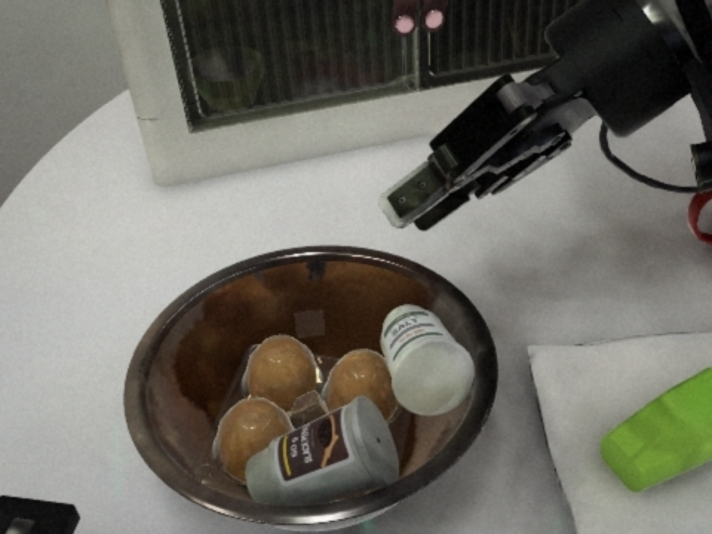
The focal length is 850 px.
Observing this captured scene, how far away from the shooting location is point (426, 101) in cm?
73.5

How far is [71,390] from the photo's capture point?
557 mm

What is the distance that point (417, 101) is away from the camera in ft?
2.404

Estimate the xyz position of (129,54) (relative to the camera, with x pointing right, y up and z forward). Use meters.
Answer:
(-0.170, 0.160, 0.643)

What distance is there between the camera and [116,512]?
485mm

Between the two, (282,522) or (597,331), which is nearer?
(282,522)

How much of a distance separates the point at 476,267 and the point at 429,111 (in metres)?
0.183

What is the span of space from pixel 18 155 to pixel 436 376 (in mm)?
838

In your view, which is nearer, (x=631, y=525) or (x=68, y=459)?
(x=631, y=525)

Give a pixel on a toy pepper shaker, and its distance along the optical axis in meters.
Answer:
(291, 466), 0.401 meters

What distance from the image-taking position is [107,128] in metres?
0.803

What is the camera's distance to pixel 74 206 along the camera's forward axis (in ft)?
2.332

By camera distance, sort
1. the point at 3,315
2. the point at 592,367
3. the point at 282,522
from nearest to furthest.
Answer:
the point at 282,522
the point at 592,367
the point at 3,315

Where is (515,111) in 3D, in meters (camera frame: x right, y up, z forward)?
(0.079, 0.076, 0.419)

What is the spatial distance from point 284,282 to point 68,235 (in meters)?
0.240

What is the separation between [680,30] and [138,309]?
15.67 inches

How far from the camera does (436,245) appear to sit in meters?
0.644

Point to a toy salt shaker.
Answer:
(436, 362)

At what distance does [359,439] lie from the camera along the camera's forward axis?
0.388 meters
